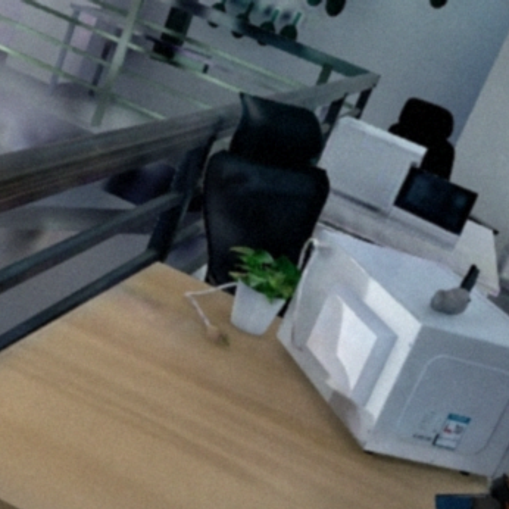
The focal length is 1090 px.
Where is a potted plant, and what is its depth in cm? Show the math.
Location: (255, 308)
Edges: (265, 251), (265, 330)
Span in pixels = 330 − 251 = 79 px
Real span ≈ 16.7 cm
Distance = focal length × real span ÷ span in pixels = 1090 × 16.7 ÷ 79 = 230.4 cm
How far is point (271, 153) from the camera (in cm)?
313.0
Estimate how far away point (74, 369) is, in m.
1.796
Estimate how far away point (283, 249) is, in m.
3.256
